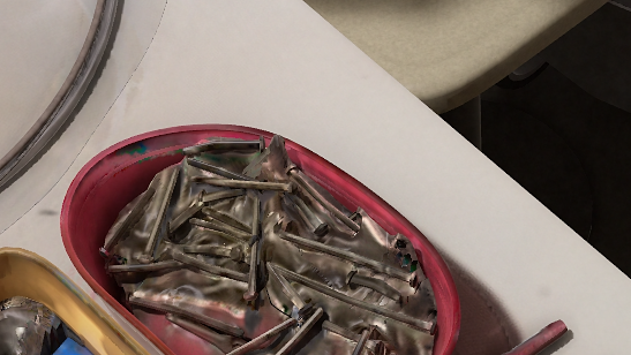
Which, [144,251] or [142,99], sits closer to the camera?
[144,251]

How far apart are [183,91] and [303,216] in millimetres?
132

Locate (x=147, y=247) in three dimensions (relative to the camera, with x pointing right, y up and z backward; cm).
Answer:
(-8.5, -3.5, -101.9)

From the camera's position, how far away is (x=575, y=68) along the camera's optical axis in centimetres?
182.9

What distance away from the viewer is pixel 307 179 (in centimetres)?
102.2

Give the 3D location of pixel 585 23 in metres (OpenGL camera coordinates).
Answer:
(0.236, 0.134, -1.765)

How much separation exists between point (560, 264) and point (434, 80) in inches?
20.57

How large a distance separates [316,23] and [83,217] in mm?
196

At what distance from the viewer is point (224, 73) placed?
1112 mm

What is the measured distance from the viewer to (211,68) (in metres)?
1.115

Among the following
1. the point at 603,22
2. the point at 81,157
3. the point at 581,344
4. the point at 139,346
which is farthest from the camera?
the point at 603,22

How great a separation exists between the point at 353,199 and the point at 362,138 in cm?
7.3

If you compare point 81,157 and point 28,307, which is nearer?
point 28,307

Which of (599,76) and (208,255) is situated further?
(599,76)

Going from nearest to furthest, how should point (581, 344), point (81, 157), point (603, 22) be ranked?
point (581, 344), point (81, 157), point (603, 22)

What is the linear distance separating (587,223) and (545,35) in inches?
18.27

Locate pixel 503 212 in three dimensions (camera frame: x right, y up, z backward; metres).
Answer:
(0.097, -0.018, -1.048)

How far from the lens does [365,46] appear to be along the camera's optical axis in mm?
1561

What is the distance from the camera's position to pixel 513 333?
1007mm

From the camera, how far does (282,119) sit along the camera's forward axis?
1.092 meters

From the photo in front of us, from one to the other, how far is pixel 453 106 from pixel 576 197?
19.01 inches

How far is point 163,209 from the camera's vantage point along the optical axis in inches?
40.56

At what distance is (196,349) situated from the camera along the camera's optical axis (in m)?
1.006
